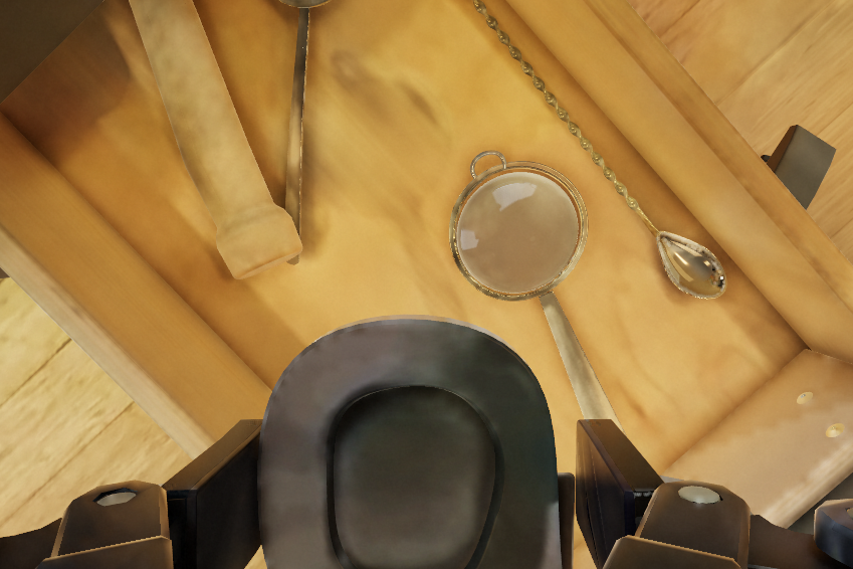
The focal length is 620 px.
my fingertips and the small strainer @ (520, 211), less than 44 centimetres apart?
(A) Yes
(B) No
Answer: A
How far must I translate sideways so my jaws align with the long utensil @ (710, 282)?
(A) 14.5 centimetres to the left
(B) 14.5 centimetres to the right
Answer: B
Is the wooden utensil @ (162, 3) to the gripper's left or to its right?
(A) right
(B) left
Answer: B
From the tips of the fingers, how far forward along the approach axis is the wooden utensil @ (162, 3)?
(A) 46.1 centimetres
(B) 29.2 centimetres
(C) 18.5 centimetres
(D) 11.7 centimetres
Answer: C
Along the approach direction, how far must the gripper still advance to reach the long utensil @ (710, 282)?
(A) 46.3 centimetres
(B) 21.4 centimetres
Answer: B
Which way, up or down in the wrist camera picture, should the jaws move so they point straight at the wooden utensil @ (162, 3)?
(A) down
(B) up
Answer: B
